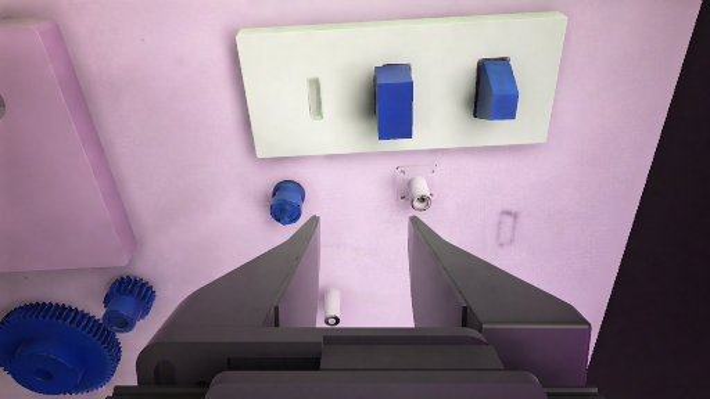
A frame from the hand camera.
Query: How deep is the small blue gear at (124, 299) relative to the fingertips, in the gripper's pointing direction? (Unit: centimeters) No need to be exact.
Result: 6 centimeters
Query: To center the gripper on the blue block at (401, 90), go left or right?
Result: right
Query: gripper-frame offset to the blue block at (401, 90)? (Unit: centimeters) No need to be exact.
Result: right 1 centimeter, then up 5 centimeters, then forward 1 centimeter
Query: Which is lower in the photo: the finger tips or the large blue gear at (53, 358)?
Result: the large blue gear at (53, 358)
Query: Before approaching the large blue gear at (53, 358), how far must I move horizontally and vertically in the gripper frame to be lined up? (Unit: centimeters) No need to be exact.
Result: left 15 centimeters, then down 8 centimeters
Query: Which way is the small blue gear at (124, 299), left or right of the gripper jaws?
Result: left
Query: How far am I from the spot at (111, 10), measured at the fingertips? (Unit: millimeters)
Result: 120 millimeters
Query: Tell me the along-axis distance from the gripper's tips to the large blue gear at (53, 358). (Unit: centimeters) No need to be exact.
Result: 6 centimeters
